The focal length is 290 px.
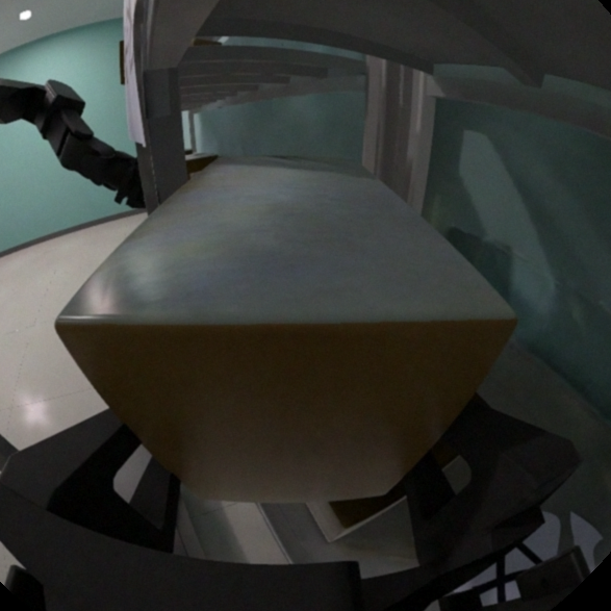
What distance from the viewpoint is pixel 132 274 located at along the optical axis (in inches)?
1.87

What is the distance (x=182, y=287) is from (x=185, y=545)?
3.047 ft

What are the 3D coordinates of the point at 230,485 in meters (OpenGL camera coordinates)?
(-0.025, -0.064, -0.086)

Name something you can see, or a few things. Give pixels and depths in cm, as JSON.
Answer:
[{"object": "white paper sign", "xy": [130, 119], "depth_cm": 20.5}]

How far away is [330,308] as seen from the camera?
0.130 ft

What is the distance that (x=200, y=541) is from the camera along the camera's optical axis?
0.740 m

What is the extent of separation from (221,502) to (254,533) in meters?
0.176

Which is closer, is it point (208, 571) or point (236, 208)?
point (208, 571)

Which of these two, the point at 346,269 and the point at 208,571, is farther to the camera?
the point at 346,269

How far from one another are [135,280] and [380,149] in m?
0.475

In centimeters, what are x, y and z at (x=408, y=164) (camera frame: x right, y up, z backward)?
(18.1, 23.8, -43.3)

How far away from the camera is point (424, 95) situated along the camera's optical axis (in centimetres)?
31.6

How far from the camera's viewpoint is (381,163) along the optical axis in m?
0.430

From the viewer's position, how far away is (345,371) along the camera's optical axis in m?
0.044

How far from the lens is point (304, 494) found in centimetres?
9.6

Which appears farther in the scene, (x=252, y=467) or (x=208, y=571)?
(x=252, y=467)

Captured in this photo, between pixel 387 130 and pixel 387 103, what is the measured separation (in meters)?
0.047

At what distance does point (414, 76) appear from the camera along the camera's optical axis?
33.7cm
